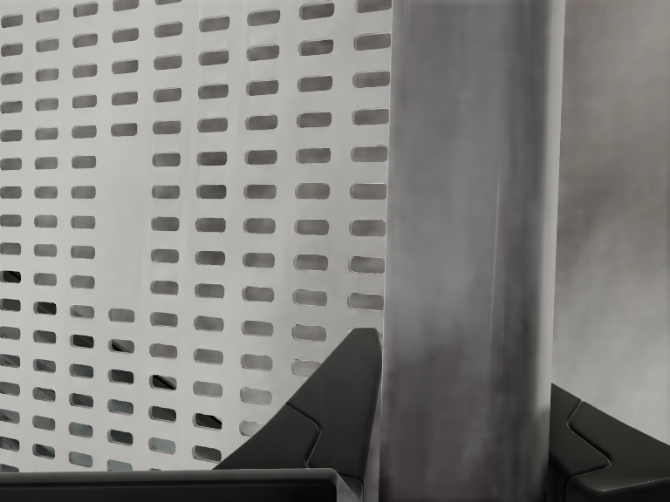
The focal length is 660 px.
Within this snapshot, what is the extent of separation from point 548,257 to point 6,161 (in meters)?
0.276

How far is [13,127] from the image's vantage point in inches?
8.59

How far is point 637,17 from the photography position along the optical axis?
21.8 centimetres

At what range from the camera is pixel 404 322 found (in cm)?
6.0

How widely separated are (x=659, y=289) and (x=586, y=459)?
0.584 feet

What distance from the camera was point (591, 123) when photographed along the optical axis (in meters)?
0.223

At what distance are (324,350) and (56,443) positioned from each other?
0.103m

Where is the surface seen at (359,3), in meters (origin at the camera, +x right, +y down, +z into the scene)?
(0.009, -0.091, 0.241)

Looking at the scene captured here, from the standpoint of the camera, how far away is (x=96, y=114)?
20.4 cm

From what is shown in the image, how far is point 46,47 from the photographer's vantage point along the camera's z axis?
0.274 meters

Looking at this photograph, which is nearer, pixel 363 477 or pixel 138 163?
pixel 363 477

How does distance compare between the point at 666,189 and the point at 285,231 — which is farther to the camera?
the point at 666,189

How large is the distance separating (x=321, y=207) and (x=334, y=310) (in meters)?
0.027

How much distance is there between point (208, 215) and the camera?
188mm

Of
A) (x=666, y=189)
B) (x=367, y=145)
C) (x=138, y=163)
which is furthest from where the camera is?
(x=666, y=189)

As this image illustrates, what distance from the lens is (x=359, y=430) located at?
0.229 feet

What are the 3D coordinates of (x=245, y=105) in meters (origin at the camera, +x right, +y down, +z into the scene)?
(-0.025, -0.040, 0.182)
